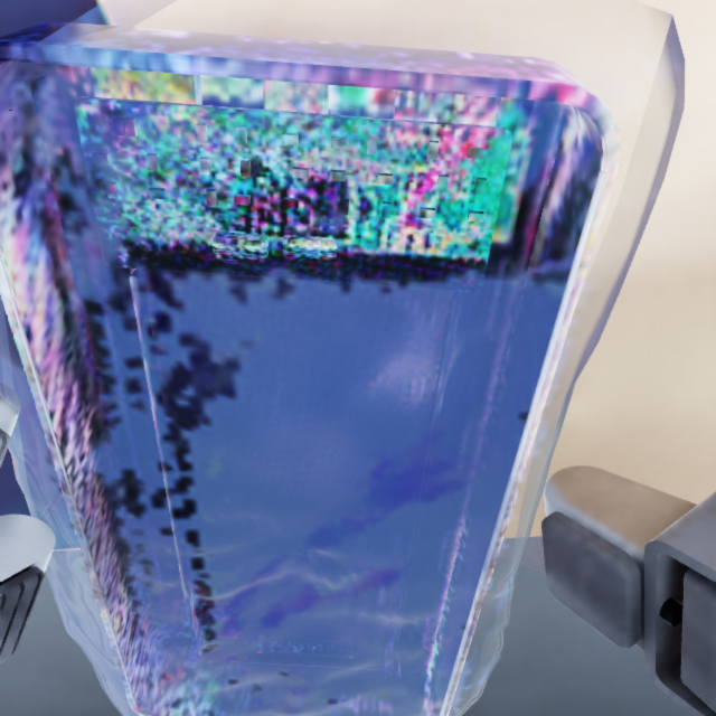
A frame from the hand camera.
* **more distant: the point at (652, 263) or the point at (706, 6):** the point at (652, 263)
* **the point at (637, 307) camera depth:** 17 centimetres
* **estimated depth of the point at (11, 411):** 10 centimetres
